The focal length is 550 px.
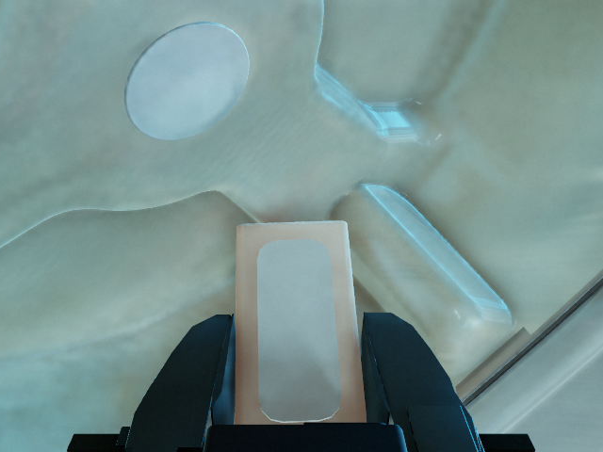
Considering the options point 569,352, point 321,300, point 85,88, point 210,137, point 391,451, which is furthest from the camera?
point 569,352

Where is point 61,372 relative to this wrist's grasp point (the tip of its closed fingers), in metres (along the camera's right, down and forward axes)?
(-0.076, 0.013, 0.021)

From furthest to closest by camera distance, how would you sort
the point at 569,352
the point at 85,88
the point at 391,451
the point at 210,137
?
the point at 569,352
the point at 210,137
the point at 85,88
the point at 391,451

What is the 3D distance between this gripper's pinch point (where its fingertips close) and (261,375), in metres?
0.017

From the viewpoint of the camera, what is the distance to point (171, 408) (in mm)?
113

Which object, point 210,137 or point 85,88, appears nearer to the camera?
point 85,88

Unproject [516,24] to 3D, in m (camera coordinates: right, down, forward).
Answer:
(0.067, -0.063, 0.171)

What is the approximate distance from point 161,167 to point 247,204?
0.124 ft

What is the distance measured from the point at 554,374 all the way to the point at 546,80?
92mm

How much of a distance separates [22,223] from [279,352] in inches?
2.72

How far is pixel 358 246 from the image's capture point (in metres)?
0.184

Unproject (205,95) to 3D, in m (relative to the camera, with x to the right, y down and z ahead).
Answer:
(-0.021, -0.028, 0.118)

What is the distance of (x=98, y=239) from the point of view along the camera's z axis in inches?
6.05

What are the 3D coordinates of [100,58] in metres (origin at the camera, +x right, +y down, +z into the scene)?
(-0.036, -0.030, 0.098)

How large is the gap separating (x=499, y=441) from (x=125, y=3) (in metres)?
0.113

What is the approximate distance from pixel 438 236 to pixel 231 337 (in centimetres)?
8.9

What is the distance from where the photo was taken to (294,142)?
0.150 metres

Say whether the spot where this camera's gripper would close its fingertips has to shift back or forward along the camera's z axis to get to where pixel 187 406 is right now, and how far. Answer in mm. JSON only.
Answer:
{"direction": "back", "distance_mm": 40}

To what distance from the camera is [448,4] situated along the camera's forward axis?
0.174 metres

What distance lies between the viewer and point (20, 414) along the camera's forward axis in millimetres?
159

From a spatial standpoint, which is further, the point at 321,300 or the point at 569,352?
the point at 569,352

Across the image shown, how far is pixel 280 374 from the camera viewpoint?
0.140 meters

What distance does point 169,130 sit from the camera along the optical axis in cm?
11.9

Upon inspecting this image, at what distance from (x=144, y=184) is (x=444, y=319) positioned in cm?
9.8

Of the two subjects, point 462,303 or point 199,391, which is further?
point 462,303

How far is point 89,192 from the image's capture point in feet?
0.388

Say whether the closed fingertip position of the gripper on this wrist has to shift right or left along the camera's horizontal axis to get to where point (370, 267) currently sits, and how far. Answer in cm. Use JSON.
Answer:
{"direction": "right", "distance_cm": 2.4}
